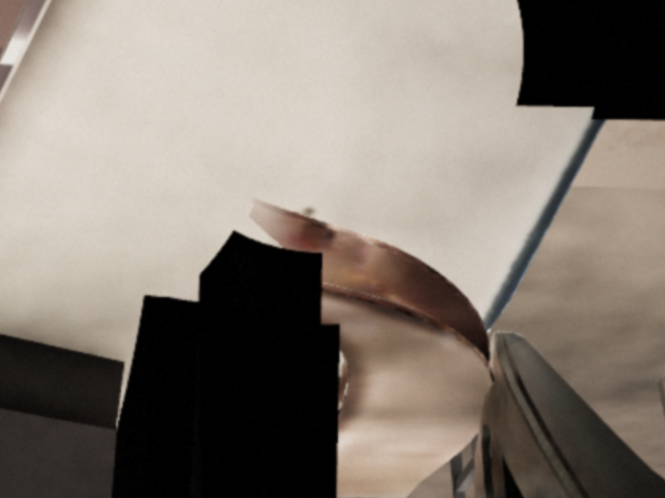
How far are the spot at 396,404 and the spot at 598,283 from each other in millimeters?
1740
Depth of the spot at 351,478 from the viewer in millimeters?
151
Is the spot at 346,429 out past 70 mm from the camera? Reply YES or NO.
YES
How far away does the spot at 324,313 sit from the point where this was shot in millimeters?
88
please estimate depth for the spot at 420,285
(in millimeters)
97
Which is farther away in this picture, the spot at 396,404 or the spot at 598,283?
spot at 598,283
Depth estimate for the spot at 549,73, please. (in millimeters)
17
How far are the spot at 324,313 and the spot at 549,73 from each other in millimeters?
71
